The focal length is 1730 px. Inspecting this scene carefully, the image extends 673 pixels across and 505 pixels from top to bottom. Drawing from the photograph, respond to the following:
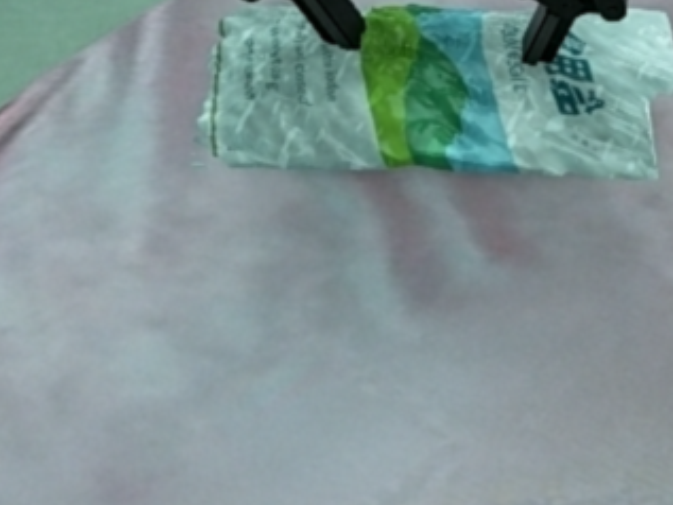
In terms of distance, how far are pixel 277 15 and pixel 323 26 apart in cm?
5.9

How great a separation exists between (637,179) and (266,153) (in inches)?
6.22

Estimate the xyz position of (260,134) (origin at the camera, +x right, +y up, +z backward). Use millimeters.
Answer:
(-33, 51, -746)

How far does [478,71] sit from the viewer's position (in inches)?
29.82

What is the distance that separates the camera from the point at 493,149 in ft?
2.39

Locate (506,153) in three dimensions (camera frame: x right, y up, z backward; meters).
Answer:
(0.072, 0.042, -0.728)

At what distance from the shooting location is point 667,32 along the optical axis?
796mm

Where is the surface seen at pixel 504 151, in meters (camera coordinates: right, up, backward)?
(0.071, 0.043, -0.729)

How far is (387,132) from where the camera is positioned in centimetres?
73.6

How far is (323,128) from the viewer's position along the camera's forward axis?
0.74 metres

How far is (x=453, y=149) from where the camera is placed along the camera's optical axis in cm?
72.9

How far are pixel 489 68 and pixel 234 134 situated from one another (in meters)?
0.12

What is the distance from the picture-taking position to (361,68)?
757mm

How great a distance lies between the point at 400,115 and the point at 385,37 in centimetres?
5.3

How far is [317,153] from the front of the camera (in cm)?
73.7

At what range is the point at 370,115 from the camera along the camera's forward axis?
743mm

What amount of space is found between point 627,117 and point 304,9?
0.15 meters

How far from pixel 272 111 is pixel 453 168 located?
0.276ft
